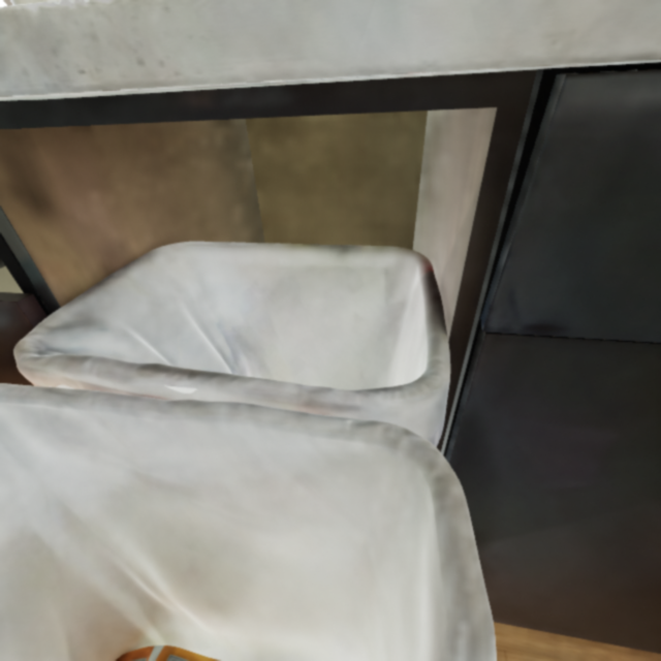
Operator: Give the depth of the point at (30, 571) relative to the camera.
[1] 21.9in [2] 11.5in
Robot: 2
Operator: The point at (262, 658) or the point at (338, 480), farther from camera?
[1] the point at (338, 480) [2] the point at (262, 658)
Robot: 2
Operator: Can you tell how far the point at (312, 217) is from the camera?
[1] 65.3in [2] 32.3in
Robot: 2
Operator: how far is it the point at (312, 217) to the point at (262, 658)
[1] 17.4in [2] 56.5in [3] 31.4in
Robot: 3
Operator: What's the as-the-crow-flies distance from the point at (509, 281) to the point at (338, 480)?
[1] 15.1in [2] 6.9in
Robot: 2
Operator: For this image, determine the depth of the point at (509, 281).
[1] 8.7in [2] 5.2in
Robot: 1
Operator: From the camera, how far is the point at (391, 468)?
[1] 16.5in [2] 69.6in [3] 33.9in [4] 8.0in
Robot: 4
